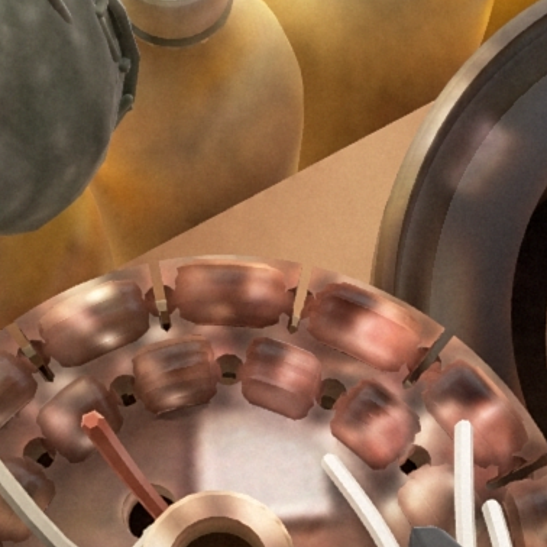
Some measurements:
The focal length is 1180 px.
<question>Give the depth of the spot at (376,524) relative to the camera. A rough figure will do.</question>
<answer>20 cm.</answer>
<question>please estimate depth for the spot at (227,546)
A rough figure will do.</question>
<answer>12 cm.</answer>
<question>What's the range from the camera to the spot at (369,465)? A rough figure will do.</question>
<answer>21 cm.</answer>
